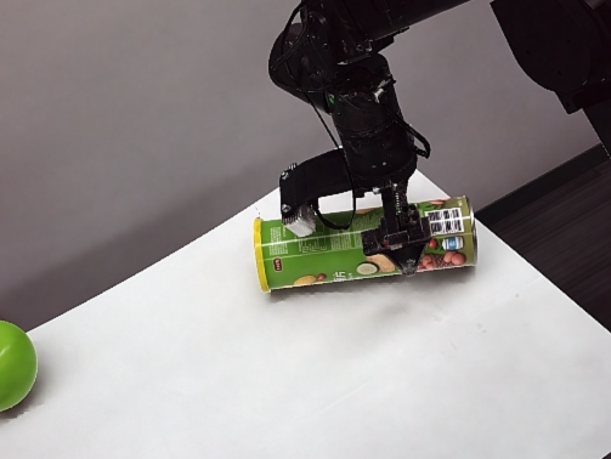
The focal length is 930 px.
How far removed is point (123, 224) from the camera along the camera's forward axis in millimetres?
1362

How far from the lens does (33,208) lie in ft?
4.153

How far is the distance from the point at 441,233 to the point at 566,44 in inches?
15.23

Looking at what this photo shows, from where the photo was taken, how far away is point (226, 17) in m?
1.248

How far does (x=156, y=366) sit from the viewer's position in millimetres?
880

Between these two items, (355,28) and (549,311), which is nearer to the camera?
(355,28)

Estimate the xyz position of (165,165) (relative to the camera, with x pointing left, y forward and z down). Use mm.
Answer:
(199, 1340, -91)

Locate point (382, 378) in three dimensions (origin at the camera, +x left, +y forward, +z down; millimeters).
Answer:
(-69, 834, 133)

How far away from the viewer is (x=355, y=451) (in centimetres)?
78.7

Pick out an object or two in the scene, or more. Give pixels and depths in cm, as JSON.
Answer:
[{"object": "green apple", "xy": [7, 352], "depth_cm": 82.9}]

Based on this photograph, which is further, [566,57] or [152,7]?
[152,7]

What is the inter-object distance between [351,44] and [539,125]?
112.3 centimetres

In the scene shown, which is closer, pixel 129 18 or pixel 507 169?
pixel 129 18

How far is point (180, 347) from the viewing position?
891 millimetres

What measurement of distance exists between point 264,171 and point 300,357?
62.2 centimetres

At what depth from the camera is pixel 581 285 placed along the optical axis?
5.612 ft

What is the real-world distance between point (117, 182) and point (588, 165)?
1033 millimetres

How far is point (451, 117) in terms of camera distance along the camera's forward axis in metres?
1.601
